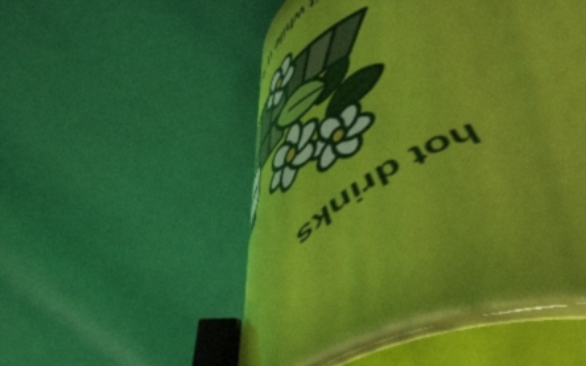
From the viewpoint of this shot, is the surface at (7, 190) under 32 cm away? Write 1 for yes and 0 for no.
1

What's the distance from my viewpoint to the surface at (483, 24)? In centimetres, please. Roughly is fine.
Approx. 13 cm

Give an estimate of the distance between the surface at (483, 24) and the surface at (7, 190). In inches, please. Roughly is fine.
Approx. 6 in

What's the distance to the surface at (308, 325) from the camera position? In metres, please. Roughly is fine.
Approx. 0.11 m

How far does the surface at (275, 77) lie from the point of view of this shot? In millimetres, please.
Approx. 159 mm

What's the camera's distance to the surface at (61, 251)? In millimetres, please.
Approx. 239 mm

